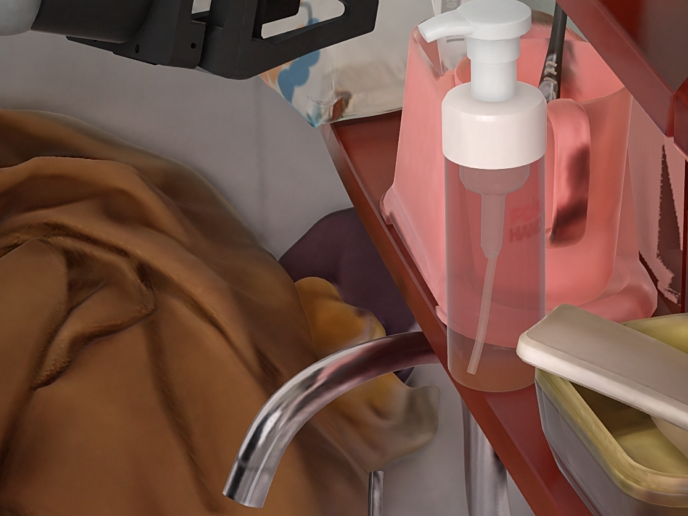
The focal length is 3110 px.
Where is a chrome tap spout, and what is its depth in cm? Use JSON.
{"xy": [273, 428], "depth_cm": 148.2}
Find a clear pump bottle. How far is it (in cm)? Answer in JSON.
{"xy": [499, 259], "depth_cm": 134.0}
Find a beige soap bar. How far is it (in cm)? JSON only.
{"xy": [631, 360], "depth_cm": 126.2}
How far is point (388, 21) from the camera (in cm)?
164.5
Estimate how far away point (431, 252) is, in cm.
146.6
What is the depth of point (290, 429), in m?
1.482
